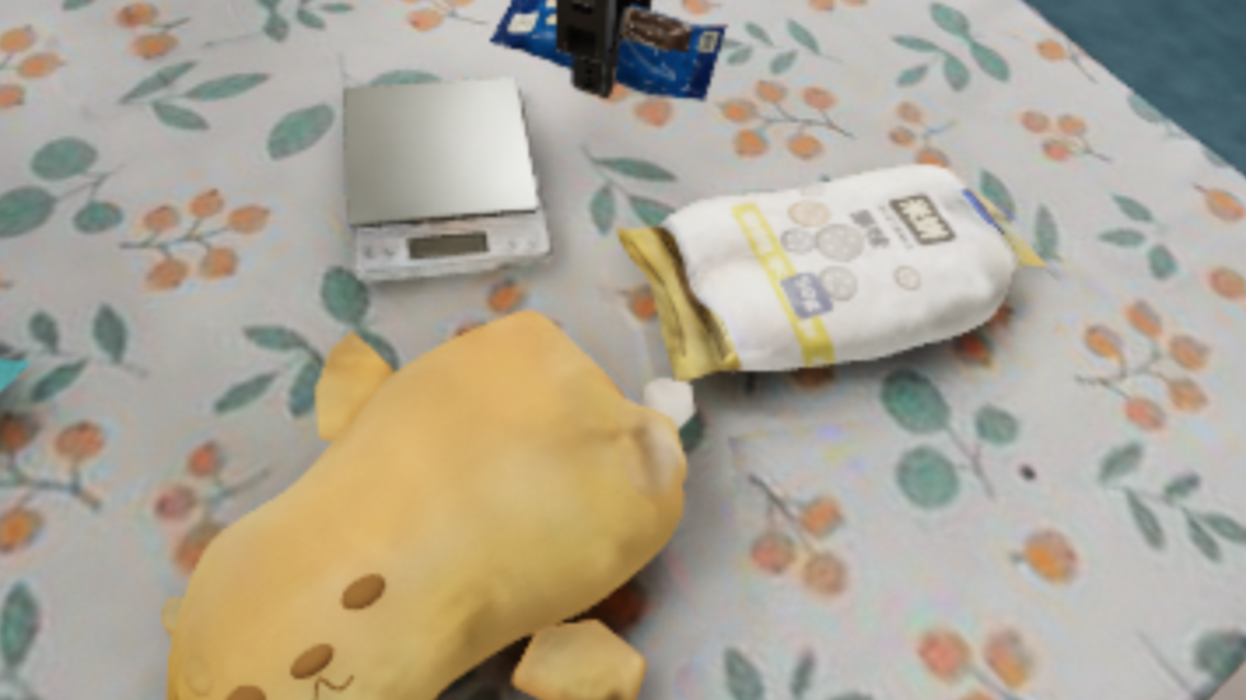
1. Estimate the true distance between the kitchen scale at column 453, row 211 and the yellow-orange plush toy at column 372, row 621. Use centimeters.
22.6
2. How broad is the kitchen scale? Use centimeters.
9.8
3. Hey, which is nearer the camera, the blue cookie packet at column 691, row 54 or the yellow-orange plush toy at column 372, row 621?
yellow-orange plush toy
